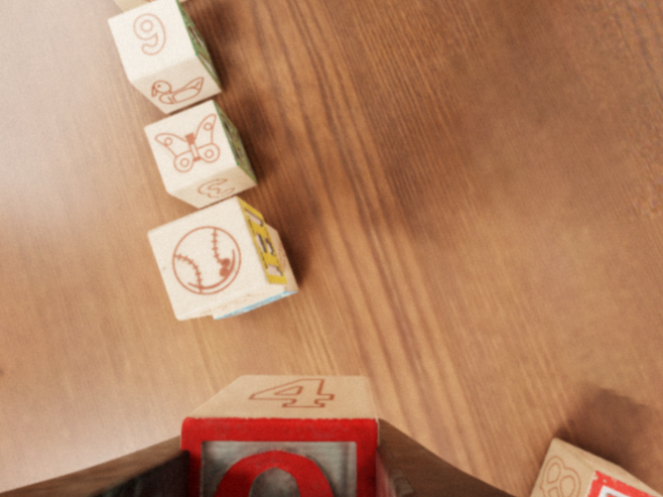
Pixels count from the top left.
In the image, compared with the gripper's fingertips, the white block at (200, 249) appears higher.
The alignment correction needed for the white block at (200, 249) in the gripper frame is 35 millimeters left and 36 millimeters up.
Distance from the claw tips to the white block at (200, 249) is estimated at 66 millimeters.
